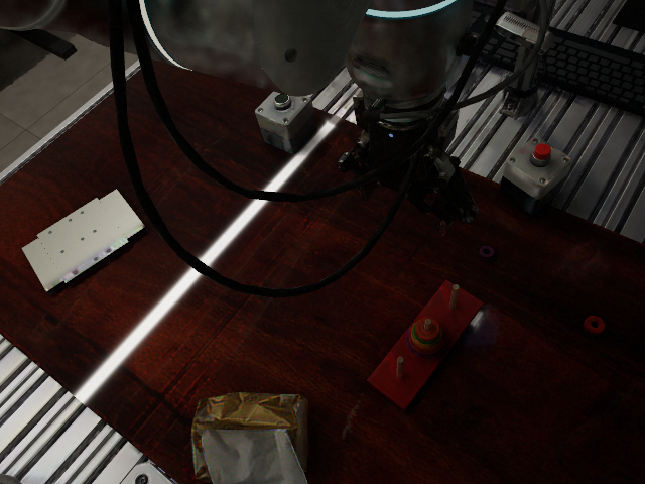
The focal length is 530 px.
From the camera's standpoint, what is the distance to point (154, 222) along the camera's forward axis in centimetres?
27.4

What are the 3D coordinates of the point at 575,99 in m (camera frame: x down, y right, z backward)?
(-0.246, 0.437, -0.898)

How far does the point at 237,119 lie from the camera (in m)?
0.972

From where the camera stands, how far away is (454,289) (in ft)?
2.184

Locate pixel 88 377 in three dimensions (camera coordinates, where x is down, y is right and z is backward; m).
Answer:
(0.187, -0.323, -0.740)

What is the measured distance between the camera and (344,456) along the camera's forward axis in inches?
25.28

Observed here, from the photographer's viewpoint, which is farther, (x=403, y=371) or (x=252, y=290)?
(x=403, y=371)

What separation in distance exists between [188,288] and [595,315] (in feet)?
1.876

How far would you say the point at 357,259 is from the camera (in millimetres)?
343

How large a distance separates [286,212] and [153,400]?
0.337 m

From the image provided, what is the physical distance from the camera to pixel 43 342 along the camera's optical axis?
2.554 feet

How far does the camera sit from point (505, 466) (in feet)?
2.010

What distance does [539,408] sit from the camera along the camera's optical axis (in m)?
0.641

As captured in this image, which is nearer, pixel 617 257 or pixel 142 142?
pixel 617 257

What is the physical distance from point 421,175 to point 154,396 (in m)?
0.482

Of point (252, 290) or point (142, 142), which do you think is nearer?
point (252, 290)

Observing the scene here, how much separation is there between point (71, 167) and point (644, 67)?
1.020 metres
